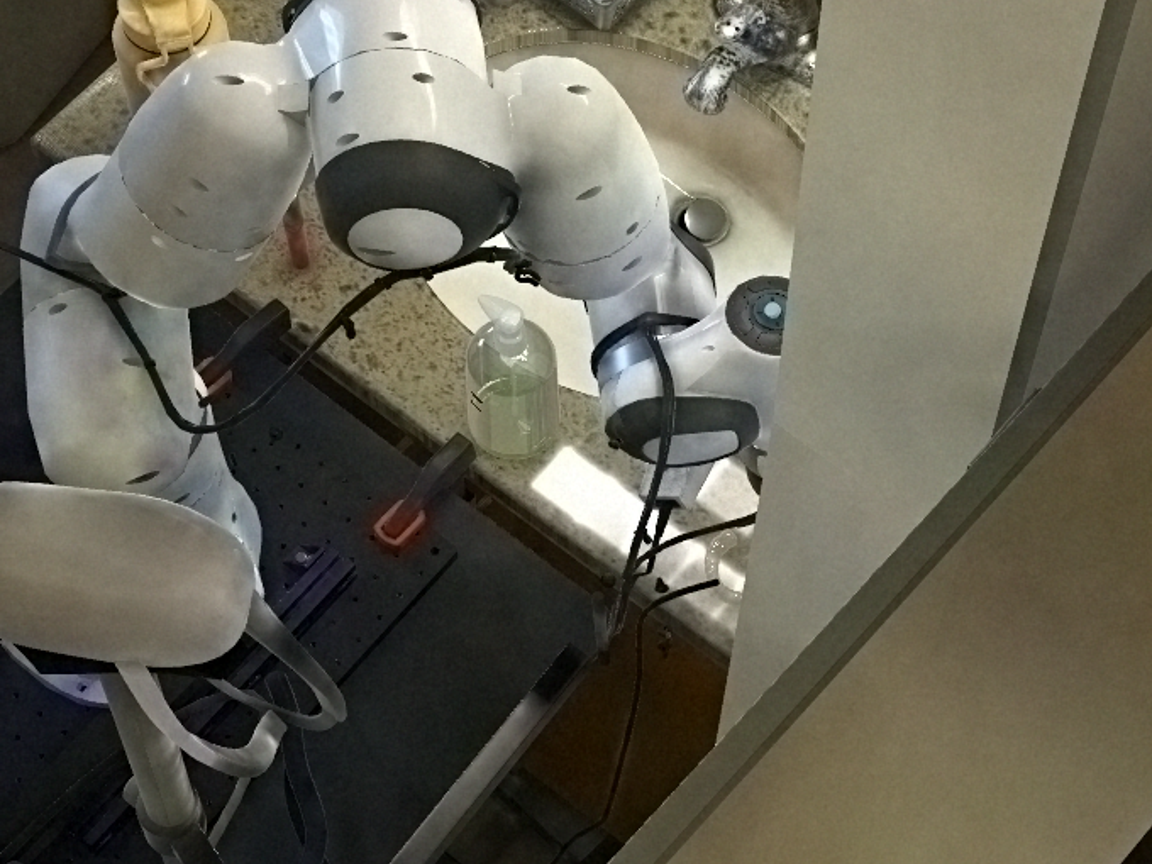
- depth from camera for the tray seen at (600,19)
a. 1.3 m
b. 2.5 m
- b
